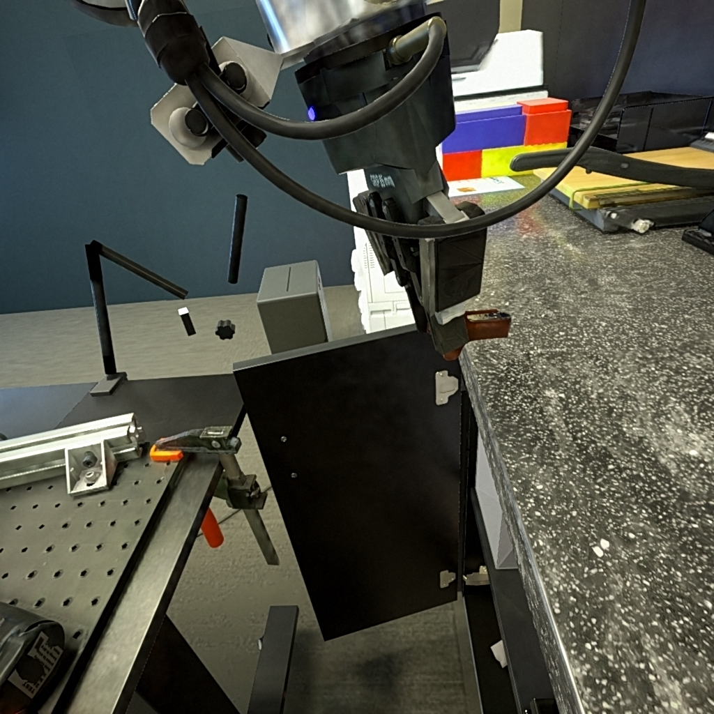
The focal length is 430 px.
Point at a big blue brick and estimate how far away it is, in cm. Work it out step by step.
Location: (496, 120)
Edges: (480, 108), (485, 149)
Apparent size = √((485 − 480)² + (149 − 108)²) = 41 px
True size ≈ 10.0 cm
Distance from the camera = focal length × true size ÷ apparent size = 430 × 10.0 ÷ 41 = 104.9 cm
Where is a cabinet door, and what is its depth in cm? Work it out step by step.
Location: (381, 496)
Edges: (277, 502), (460, 446)
Apparent size = √((460 − 277)² + (502 − 446)²) = 191 px
True size ≈ 30.8 cm
Distance from the camera = focal length × true size ÷ apparent size = 430 × 30.8 ÷ 191 = 69.3 cm
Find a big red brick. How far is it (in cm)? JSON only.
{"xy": [553, 116], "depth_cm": 98.1}
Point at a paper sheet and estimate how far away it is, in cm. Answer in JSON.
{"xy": [509, 185], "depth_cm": 98.4}
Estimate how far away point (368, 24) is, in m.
0.18
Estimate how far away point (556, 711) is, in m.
0.44
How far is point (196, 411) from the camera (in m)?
0.58
